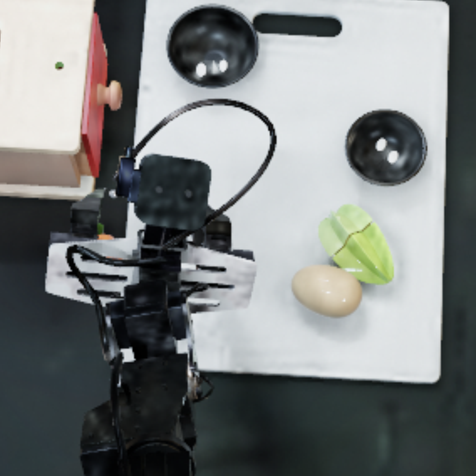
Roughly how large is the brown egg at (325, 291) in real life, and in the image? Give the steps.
Real size ≈ 5.8 cm
Edges: (292, 291), (362, 291)
Size in pixels = 362 - 292 = 70 px
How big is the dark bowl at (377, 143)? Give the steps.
Real size ≈ 7.0 cm
Edges: (345, 147), (426, 147)
Size in pixels = 426 - 345 = 81 px
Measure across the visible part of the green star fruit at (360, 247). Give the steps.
Real size ≈ 7.6 cm
Edges: (328, 215), (392, 279)
Size in pixels = √((392 - 328)² + (279 - 215)²) = 91 px
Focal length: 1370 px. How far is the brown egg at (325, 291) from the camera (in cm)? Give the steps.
Distance from the camera = focal length · real size / size in pixels = 1370 · 5.8 / 70 = 113.5 cm
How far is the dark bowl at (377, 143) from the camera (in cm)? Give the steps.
Distance from the camera = focal length · real size / size in pixels = 1370 · 7.0 / 81 = 118.4 cm
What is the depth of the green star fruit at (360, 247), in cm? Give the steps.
Distance from the camera = focal length · real size / size in pixels = 1370 · 7.6 / 91 = 114.4 cm
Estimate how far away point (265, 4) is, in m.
1.246
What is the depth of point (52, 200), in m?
1.201
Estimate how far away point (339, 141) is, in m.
1.213
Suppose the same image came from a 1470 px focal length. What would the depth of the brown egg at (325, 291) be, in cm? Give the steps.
Distance from the camera = focal length · real size / size in pixels = 1470 · 5.8 / 70 = 121.8 cm
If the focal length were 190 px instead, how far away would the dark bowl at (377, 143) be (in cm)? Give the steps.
Distance from the camera = focal length · real size / size in pixels = 190 · 7.0 / 81 = 16.4 cm
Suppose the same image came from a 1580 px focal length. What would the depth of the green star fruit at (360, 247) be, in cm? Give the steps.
Distance from the camera = focal length · real size / size in pixels = 1580 · 7.6 / 91 = 132.0 cm
